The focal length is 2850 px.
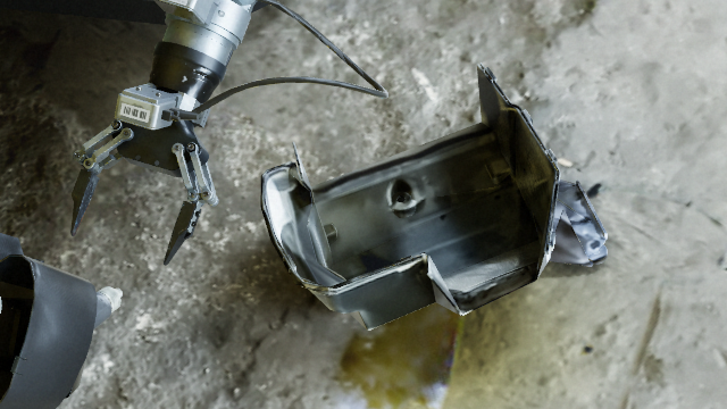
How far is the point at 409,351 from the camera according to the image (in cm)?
277.4

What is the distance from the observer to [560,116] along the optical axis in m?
2.910

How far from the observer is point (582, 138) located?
2.894 m

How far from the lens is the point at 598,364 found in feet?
9.031

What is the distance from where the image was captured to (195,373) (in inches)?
109.34

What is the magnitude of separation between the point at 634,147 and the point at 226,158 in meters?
0.414

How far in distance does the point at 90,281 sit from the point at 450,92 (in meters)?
0.420

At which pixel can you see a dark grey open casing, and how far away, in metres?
(506, 176), 2.859 metres

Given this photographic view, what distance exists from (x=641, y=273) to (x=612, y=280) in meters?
0.029

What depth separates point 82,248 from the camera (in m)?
2.863

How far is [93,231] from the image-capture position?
113.12 inches

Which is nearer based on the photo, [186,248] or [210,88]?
[210,88]

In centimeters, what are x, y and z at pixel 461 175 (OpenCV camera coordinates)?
(9.8, -2.9, 284.8)

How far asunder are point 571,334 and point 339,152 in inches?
12.52

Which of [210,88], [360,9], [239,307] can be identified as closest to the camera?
[210,88]

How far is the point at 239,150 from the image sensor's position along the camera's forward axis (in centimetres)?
291.4

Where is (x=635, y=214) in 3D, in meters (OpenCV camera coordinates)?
(0.271, 0.010, 2.841)
